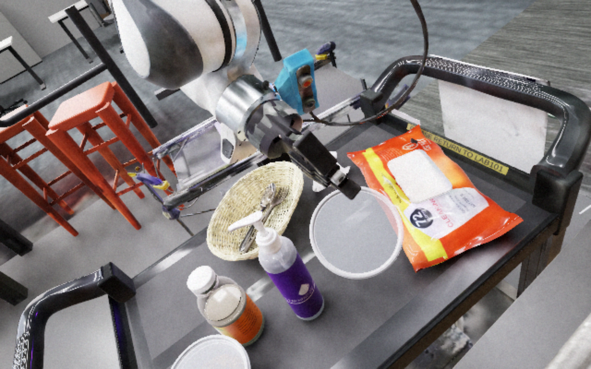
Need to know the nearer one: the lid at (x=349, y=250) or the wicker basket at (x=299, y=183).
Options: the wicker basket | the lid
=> the lid
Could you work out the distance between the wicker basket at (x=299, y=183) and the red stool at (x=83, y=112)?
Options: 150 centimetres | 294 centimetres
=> 150 centimetres
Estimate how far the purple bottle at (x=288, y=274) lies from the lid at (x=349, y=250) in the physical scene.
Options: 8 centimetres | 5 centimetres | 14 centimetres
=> 8 centimetres
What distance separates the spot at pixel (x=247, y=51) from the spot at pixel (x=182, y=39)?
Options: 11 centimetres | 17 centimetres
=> 11 centimetres
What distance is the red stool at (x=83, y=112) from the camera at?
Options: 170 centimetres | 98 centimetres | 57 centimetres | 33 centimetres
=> 170 centimetres
